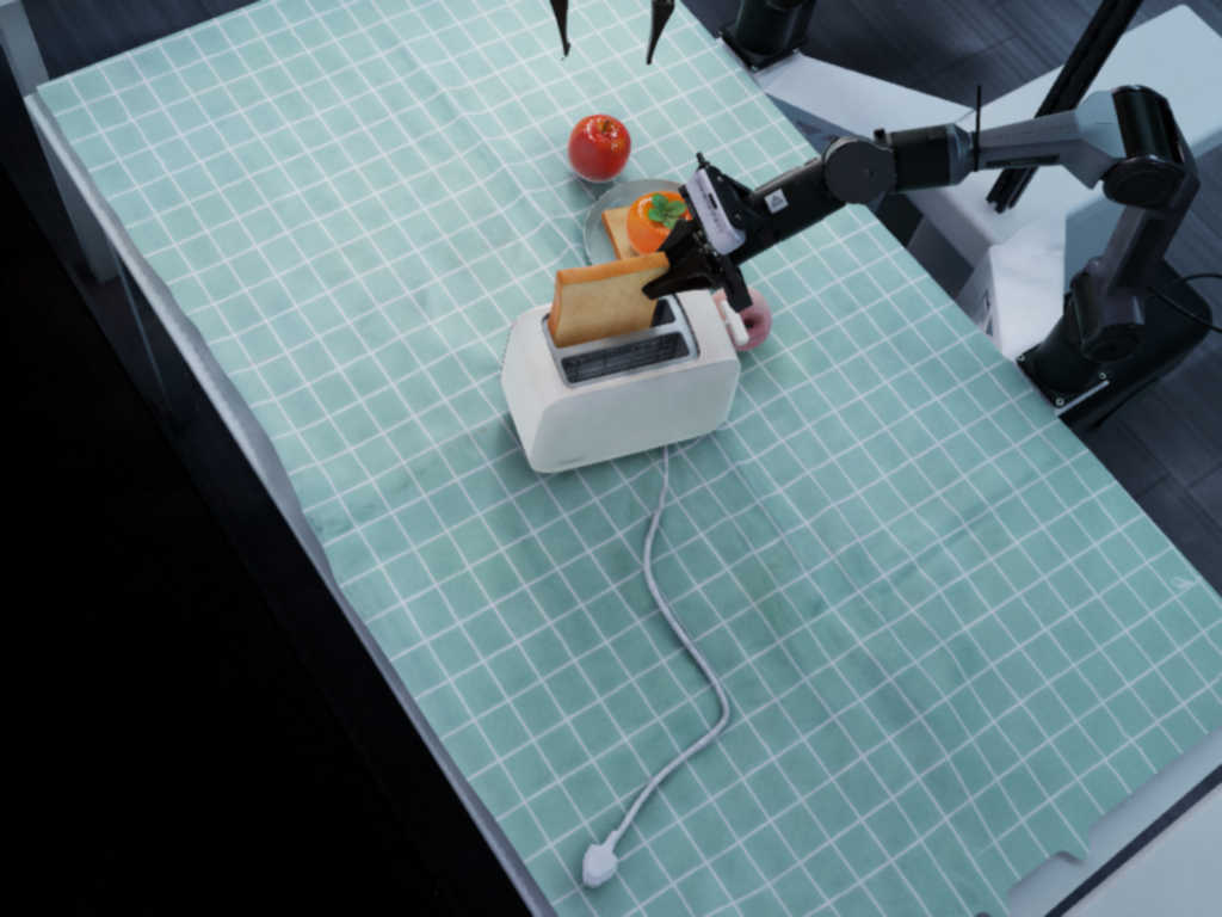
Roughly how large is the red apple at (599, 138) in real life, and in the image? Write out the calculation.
Actual span: about 7.9 cm
Edge pixels: (599, 114), (599, 182)
Span in the image = 182 - 114 = 68 px
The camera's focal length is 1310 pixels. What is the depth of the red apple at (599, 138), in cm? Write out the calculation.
Distance from the camera = focal length * actual span / span in the image = 1310 * 7.9 / 68 = 152.2 cm
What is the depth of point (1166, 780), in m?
1.350
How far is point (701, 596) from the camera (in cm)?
137.3
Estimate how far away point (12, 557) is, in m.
2.075
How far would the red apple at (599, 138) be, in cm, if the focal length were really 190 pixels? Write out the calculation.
Distance from the camera = focal length * actual span / span in the image = 190 * 7.9 / 68 = 22.1 cm
